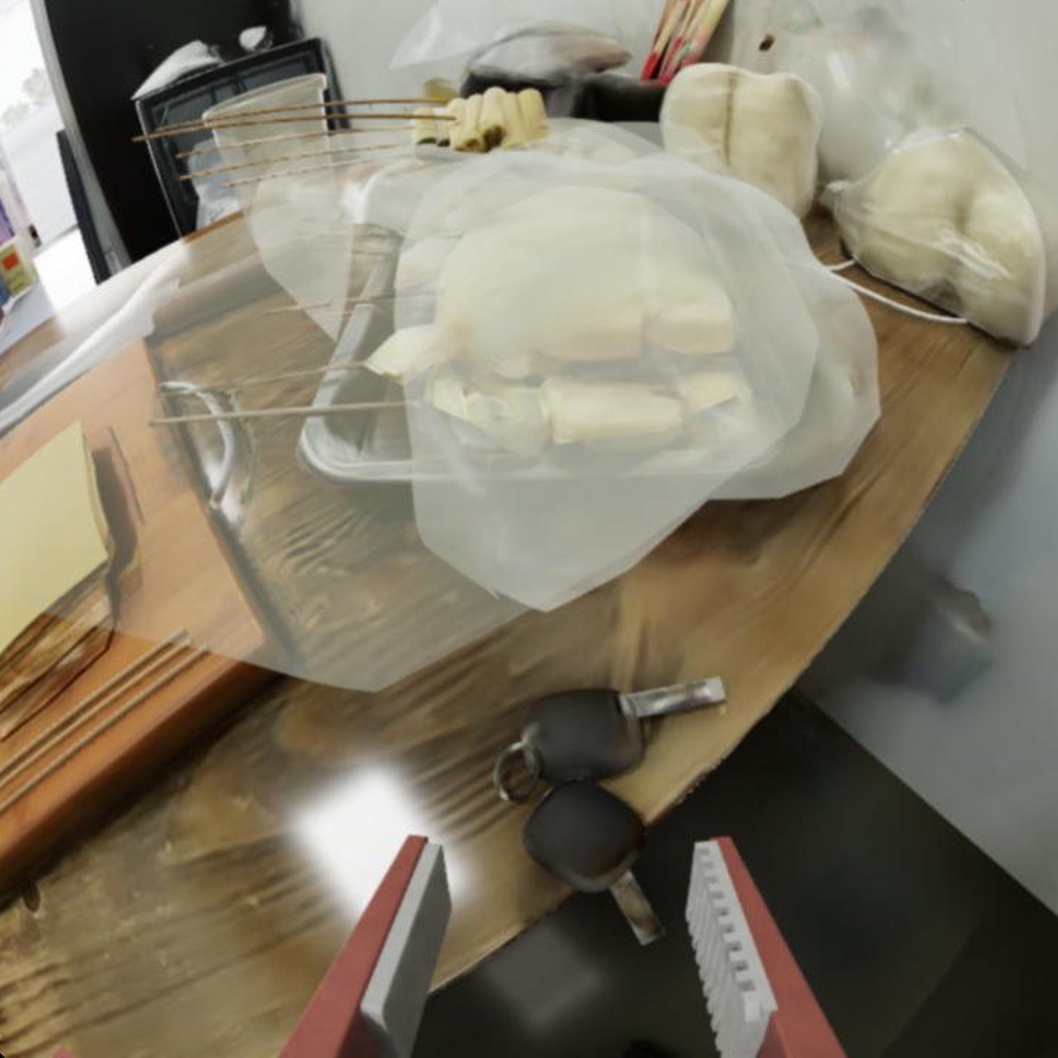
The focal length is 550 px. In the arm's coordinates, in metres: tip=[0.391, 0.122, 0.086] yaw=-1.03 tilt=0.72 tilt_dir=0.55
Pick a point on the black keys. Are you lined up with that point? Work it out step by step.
Black keys: pixel (591, 857)
Where the gripper would land if lowered straight down: (571, 880)
Offset right in the picture ~ 0.004 m
Offset up in the picture ~ 0.005 m
Picture right, in the arm's axes = (cos(yaw), sin(yaw)) = (cos(-1.03), sin(-1.03)) = (0.515, -0.857)
Picture up, in the arm's axes = (-sin(yaw), cos(yaw)) = (0.857, 0.515)
Move = offset right * picture right + offset up * picture up = 0.004 * (0.515, -0.857) + 0.005 * (0.857, 0.515) = (0.006, -0.001) m
Goal = tip + move = (0.391, 0.122) + (0.006, -0.001) = (0.397, 0.121) m
Length of the move = sqrt(0.006**2 + (-0.001)**2) = 0.006 m
Lined up (within 0.02 m)? 0.006 < 0.02, so yes
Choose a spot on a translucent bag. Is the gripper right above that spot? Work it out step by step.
Translucent bag: pixel (629, 290)
Where the gripper would land if lowered straight down: (571, 880)
Offset right in the picture ~ 0.011 m
Offset up in the picture ~ 0.086 m
Picture right, in the arm's axes = (cos(yaw), sin(yaw)) = (cos(-1.03), sin(-1.03)) = (0.515, -0.857)
Picture up, in the arm's axes = (-sin(yaw), cos(yaw)) = (0.857, 0.515)
Move = offset right * picture right + offset up * picture up = 0.011 * (0.515, -0.857) + 0.086 * (0.857, 0.515) = (0.079, 0.035) m
Goal = tip + move = (0.391, 0.122) + (0.079, 0.035) = (0.470, 0.157) m
Length of the move = sqrt(0.079**2 + 0.035**2) = 0.086 m
Lined up (within 0.02 m)? 0.086 >= 0.02, so no
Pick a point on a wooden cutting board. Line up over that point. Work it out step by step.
Wooden cutting board: pixel (131, 755)
Where the gripper would land if lowered straight down: (571, 880)
Offset right in the picture ~ -0.135 m
Offset up in the picture ~ 0.014 m
Picture right, in the arm's axes = (cos(yaw), sin(yaw)) = (cos(-1.03), sin(-1.03)) = (0.515, -0.857)
Picture up, in the arm's axes = (-sin(yaw), cos(yaw)) = (0.857, 0.515)
Move = offset right * picture right + offset up * picture up = -0.135 * (0.515, -0.857) + 0.014 * (0.857, 0.515) = (-0.058, 0.123) m
Goal = tip + move = (0.391, 0.122) + (-0.058, 0.123) = (0.333, 0.245) m
Length of the move = sqrt((-0.058)**2 + 0.123**2) = 0.136 m
Already lined up (within 0.02 m)? 0.136 >= 0.02, so no
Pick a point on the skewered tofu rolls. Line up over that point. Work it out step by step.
Skewered tofu rolls: pixel (490, 123)
Where the gripper would land if lowered straight down: (571, 880)
Offset right in the picture ~ -0.048 m
Offset up in the picture ~ 0.328 m
Picture right, in the arm's axes = (cos(yaw), sin(yaw)) = (cos(-1.03), sin(-1.03)) = (0.515, -0.857)
Picture up, in the arm's axes = (-sin(yaw), cos(yaw)) = (0.857, 0.515)
Move = offset right * picture right + offset up * picture up = -0.048 * (0.515, -0.857) + 0.328 * (0.857, 0.515) = (0.256, 0.210) m
Goal = tip + move = (0.391, 0.122) + (0.256, 0.210) = (0.647, 0.332) m
Length of the move = sqrt(0.256**2 + 0.210**2) = 0.331 m
Already lined up (within 0.02 m)? 0.331 >= 0.02, so no
